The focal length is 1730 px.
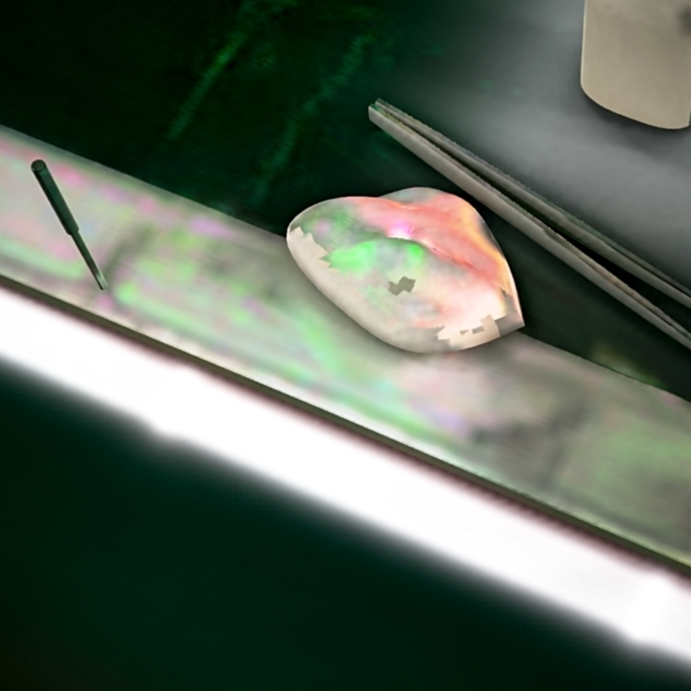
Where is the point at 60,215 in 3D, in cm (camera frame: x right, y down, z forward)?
(-6.7, -3.0, 40.4)

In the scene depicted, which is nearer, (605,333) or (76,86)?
(605,333)

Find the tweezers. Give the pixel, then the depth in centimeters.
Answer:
(393, 121), 44.2 centimeters

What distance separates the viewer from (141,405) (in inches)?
16.95

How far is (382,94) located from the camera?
456 millimetres

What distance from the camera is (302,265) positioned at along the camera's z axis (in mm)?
430

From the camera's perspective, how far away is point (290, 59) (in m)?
0.464

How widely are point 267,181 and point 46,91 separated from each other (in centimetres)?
6.8

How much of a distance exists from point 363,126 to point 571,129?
0.054 meters

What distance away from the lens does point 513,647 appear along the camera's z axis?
1.302 ft

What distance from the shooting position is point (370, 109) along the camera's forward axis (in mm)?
445

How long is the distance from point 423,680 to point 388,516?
40 mm

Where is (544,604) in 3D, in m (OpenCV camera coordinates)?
(0.046, 0.060, 0.400)

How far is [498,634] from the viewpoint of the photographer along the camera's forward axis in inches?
15.69

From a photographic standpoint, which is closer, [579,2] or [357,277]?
[357,277]

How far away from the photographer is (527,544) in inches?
16.01

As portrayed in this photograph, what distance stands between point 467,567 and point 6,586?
110mm

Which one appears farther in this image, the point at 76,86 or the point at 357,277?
the point at 76,86
